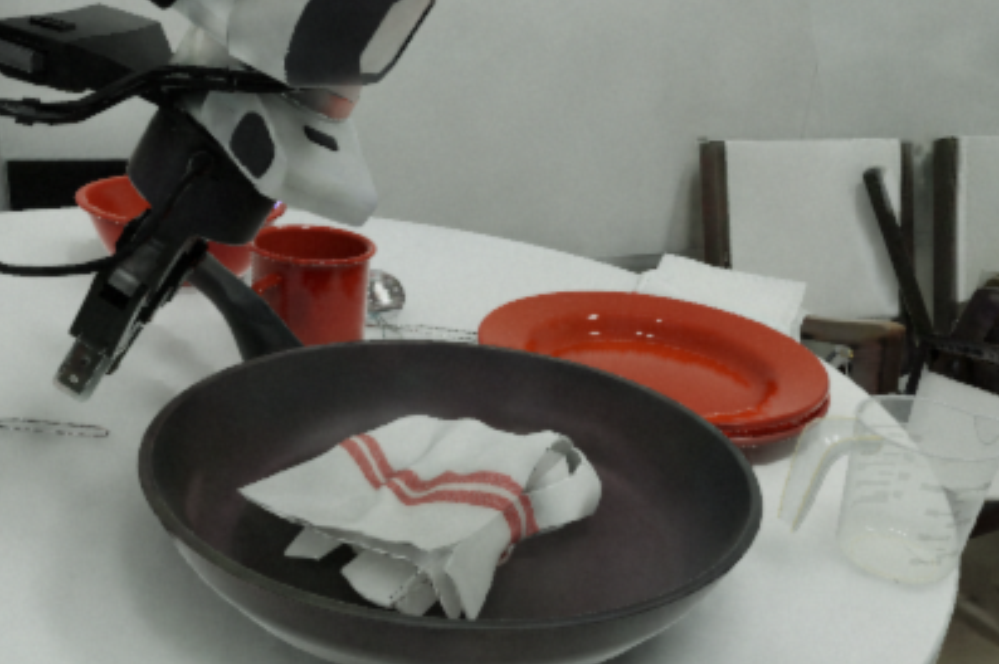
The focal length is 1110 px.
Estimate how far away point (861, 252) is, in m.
1.89
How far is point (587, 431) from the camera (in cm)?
69.4
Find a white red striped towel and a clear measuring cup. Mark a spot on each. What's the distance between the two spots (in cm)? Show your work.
White red striped towel: at (441, 534), depth ≈ 53.5 cm
Clear measuring cup: at (899, 486), depth ≈ 58.8 cm
Difference across the image ≈ 23.8 cm
Depth difference = 58.8 - 53.5 = 5.3 cm
Total distance = sqrt(difference across the image^2 + depth difference^2) = sqrt(23.8^2 + 5.3^2) = 24.4 cm
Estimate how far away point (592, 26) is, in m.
1.53
